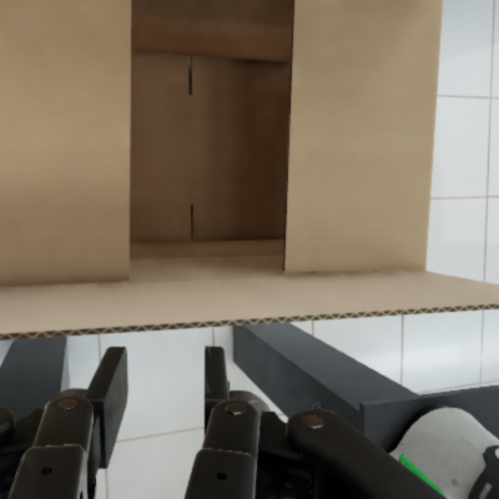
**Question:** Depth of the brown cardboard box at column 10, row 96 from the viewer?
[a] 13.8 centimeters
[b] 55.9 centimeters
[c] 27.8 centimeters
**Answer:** c

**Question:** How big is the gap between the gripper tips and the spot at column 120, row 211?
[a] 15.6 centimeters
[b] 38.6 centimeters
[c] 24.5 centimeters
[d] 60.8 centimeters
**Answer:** a

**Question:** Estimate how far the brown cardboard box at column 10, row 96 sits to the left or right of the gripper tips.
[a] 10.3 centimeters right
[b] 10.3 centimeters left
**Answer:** b

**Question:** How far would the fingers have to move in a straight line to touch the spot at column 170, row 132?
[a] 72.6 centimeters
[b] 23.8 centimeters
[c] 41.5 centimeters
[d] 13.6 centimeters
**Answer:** c

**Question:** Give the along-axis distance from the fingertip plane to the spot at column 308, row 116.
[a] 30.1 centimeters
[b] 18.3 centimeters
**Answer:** b

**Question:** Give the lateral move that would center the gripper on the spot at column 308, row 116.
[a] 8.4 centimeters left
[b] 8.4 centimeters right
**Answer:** b

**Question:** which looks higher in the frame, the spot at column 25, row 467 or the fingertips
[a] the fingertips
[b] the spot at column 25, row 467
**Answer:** a

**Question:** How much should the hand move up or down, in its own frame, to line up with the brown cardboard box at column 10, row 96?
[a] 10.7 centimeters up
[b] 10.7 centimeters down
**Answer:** a

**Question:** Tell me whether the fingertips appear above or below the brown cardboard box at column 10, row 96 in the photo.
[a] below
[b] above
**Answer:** a

